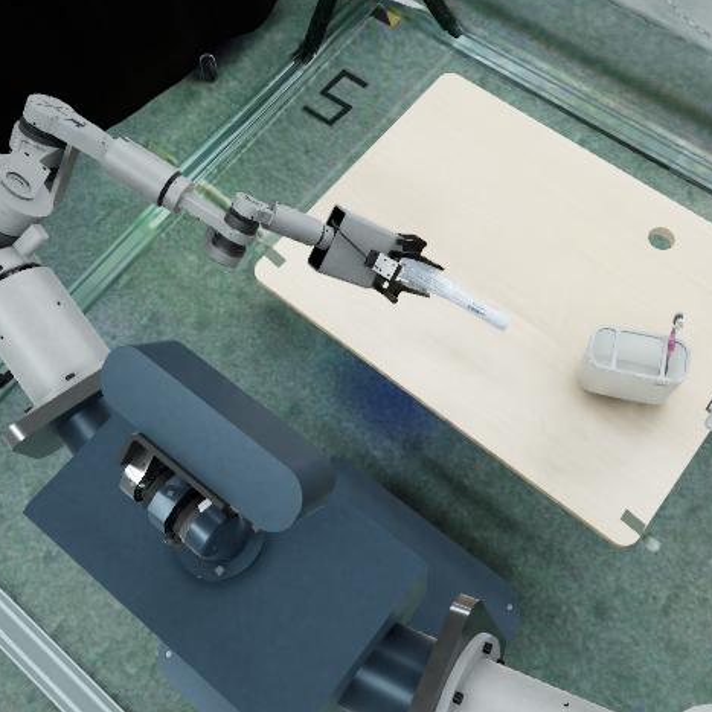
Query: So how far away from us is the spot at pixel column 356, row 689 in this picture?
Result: About 0.62 m.
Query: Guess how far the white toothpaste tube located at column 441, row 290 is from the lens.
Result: 1.23 m from the camera.
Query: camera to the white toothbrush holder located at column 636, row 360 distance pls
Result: The white toothbrush holder located at column 636, row 360 sits about 1.29 m away.
